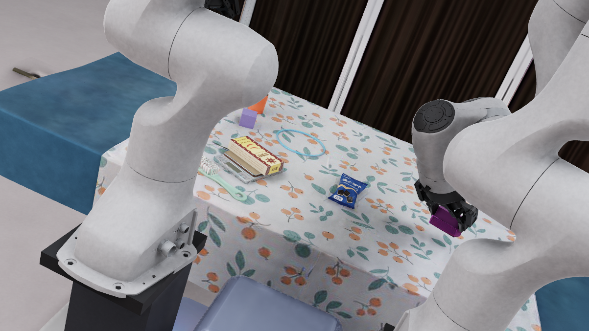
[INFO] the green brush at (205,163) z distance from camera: 1.21 m.
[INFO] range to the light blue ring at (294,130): 1.53 m.
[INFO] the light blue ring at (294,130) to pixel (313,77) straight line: 0.67 m.
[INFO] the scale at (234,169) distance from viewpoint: 1.24 m.
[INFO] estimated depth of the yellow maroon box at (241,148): 1.27 m.
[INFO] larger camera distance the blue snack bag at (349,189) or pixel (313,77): Pixel (313,77).
